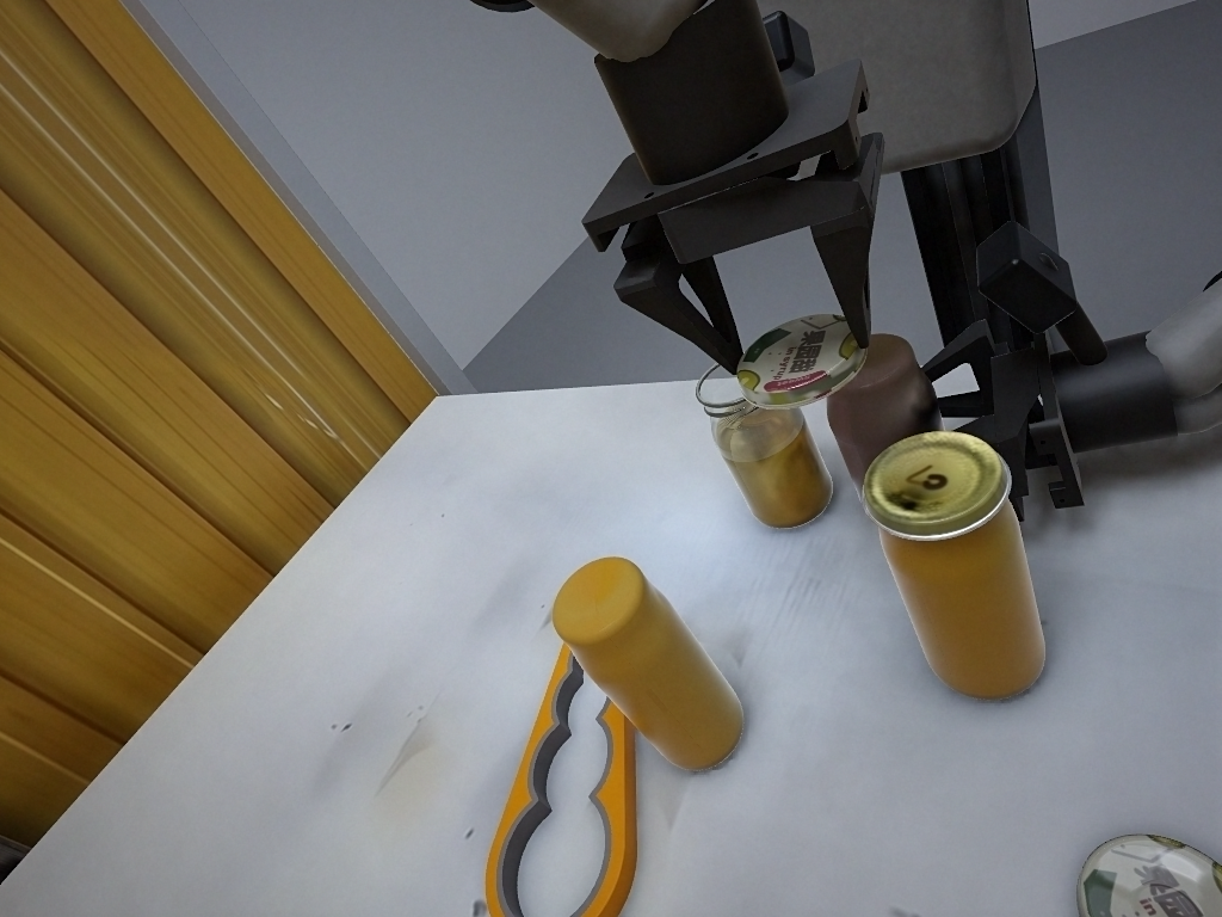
required jaw opening for the tall jar near <616, 625> (cm): 5.5
dist the tall jar near <616, 625> to the small glass jar near <767, 451> (cm): 18.1
lens-to-small glass jar near <767, 451> distance (cm): 44.9
